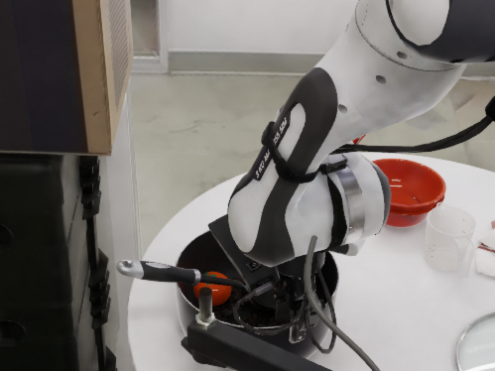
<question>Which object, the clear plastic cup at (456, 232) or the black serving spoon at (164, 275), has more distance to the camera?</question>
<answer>The clear plastic cup.</answer>
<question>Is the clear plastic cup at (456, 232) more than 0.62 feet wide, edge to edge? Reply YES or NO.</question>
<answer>NO.</answer>
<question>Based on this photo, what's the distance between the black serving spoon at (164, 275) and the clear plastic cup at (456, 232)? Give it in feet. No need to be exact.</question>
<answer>2 feet.</answer>
